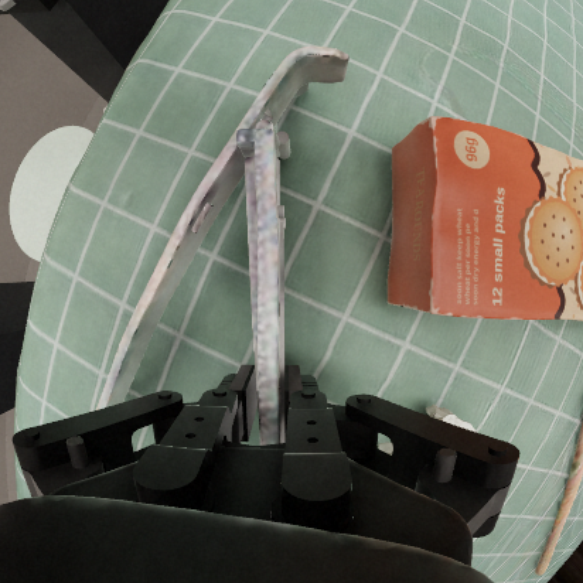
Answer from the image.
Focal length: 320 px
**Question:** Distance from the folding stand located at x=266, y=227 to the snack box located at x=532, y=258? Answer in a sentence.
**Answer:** The distance from the snack box located at x=532, y=258 to the folding stand located at x=266, y=227 is 118 mm.

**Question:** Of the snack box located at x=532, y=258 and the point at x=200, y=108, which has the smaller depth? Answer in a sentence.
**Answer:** Looking at the snack box located at x=532, y=258 and the point at x=200, y=108, what sits nearer the lens is the snack box located at x=532, y=258.

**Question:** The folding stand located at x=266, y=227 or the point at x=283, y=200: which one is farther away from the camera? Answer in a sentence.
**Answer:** Of the folding stand located at x=266, y=227 and the point at x=283, y=200, the more remote from the camera is the point at x=283, y=200.

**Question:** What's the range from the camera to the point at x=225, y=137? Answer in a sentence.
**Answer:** From the lens, the point at x=225, y=137 is about 163 mm away.

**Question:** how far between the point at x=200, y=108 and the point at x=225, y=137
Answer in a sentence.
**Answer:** Taking depth into account, the point at x=200, y=108 and the point at x=225, y=137 are 26 mm apart.

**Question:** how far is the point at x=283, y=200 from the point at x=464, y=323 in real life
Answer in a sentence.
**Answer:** Measured point to point, the point at x=464, y=323 and the point at x=283, y=200 are 125 mm apart.

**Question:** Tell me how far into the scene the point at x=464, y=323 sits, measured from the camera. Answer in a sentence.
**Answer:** In this image, the depth of the point at x=464, y=323 is roughly 171 mm.

